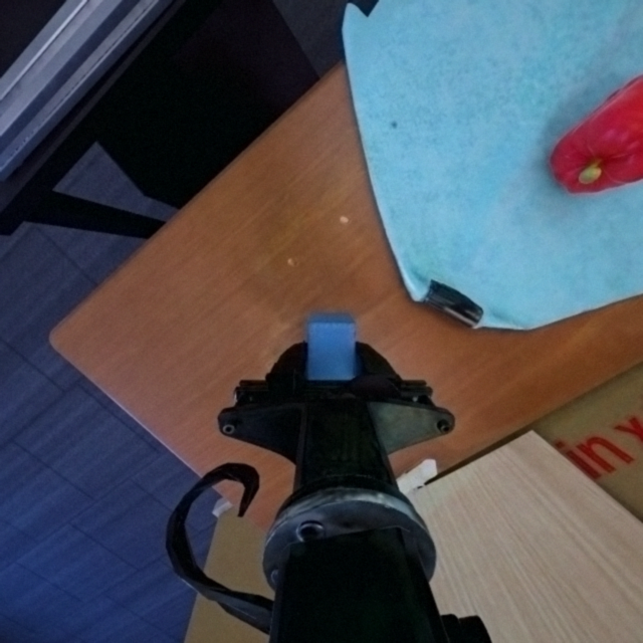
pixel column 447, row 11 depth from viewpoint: 13.6 centimetres.
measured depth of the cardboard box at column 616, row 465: 17.1 centimetres.
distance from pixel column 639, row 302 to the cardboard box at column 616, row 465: 13.7 centimetres.
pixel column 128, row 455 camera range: 107.5 centimetres.
